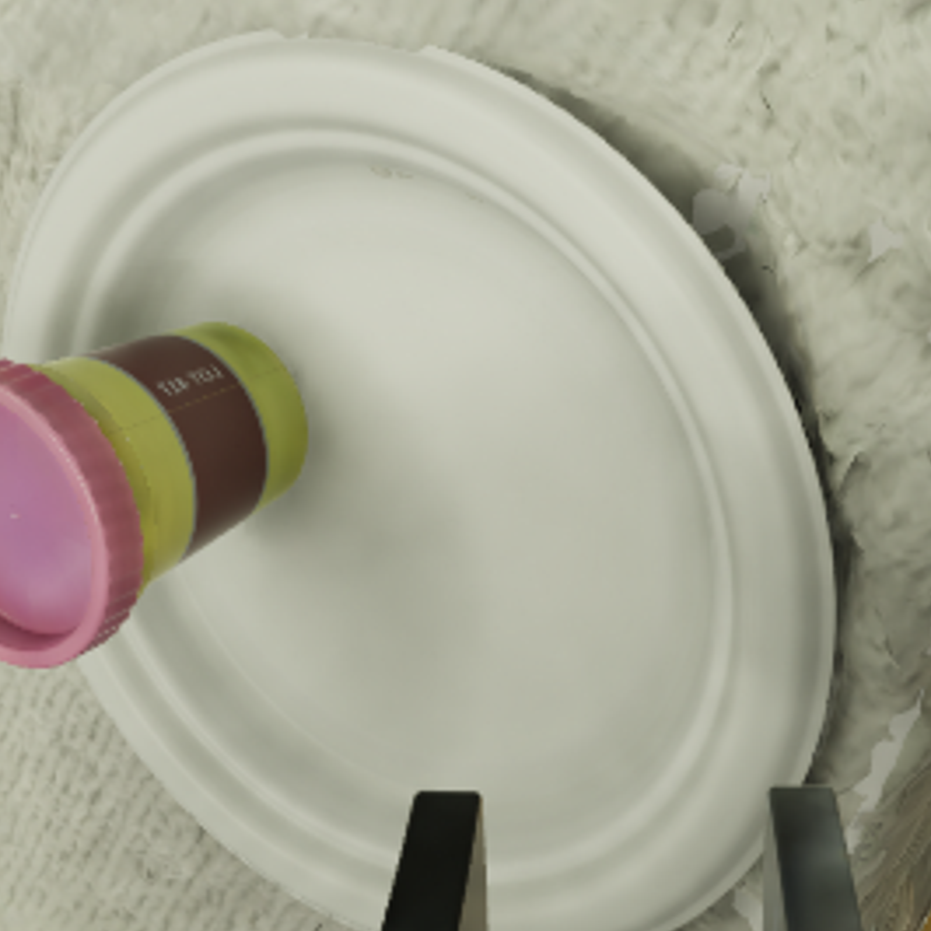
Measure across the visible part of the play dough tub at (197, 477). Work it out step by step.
True span ≈ 3.8 cm
Edge pixels: (144, 336), (234, 527)
Apparent span = √((234 − 144)² + (527 − 336)²) = 211 px
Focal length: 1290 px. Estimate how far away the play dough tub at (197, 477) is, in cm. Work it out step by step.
Distance = focal length × true span / apparent span = 1290 × 3.8 / 211 = 23.2 cm
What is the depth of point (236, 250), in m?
0.240
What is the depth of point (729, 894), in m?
0.222
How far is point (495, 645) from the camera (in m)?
0.239
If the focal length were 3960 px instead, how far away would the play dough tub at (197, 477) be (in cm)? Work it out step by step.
Distance = focal length × true span / apparent span = 3960 × 3.8 / 211 = 71.3 cm
